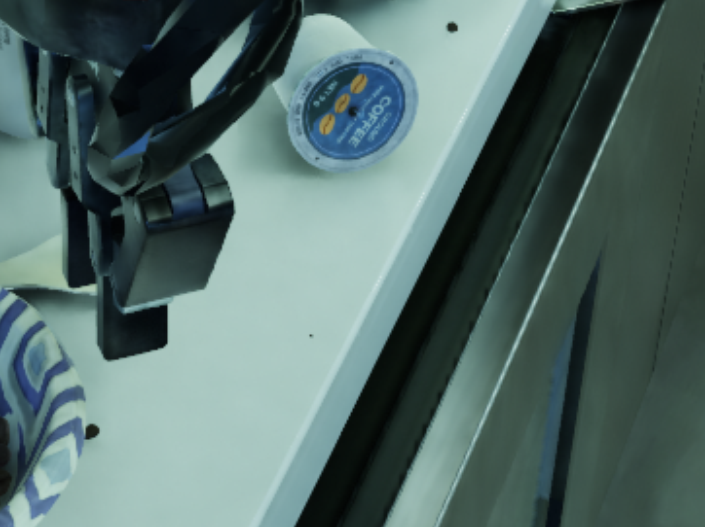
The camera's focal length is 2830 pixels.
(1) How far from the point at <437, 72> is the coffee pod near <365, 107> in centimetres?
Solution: 6.8 cm.
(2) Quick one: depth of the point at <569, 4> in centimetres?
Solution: 120.3 cm.
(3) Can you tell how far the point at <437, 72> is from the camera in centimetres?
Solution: 108.7 cm.
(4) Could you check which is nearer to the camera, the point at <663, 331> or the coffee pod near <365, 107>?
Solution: The coffee pod near <365, 107>.
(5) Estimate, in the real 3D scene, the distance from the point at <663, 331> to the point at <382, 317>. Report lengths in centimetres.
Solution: 106.8 cm.
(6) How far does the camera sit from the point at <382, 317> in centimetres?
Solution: 101.2 cm.
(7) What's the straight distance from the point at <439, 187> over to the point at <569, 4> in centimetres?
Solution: 18.3 cm.
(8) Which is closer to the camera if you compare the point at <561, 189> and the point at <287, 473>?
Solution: The point at <287, 473>.
